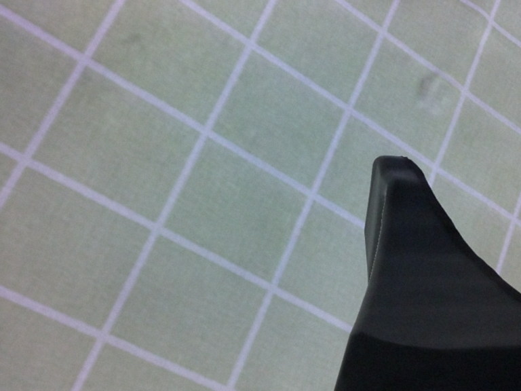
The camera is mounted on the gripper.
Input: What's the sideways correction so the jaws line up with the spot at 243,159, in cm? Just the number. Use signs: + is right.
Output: -4.6
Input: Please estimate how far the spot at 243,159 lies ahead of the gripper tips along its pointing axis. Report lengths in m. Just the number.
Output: 0.083
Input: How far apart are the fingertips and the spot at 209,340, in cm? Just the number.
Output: 11.0
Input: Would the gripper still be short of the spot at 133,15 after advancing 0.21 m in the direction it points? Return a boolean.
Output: false
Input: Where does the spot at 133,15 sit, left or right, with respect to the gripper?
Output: left
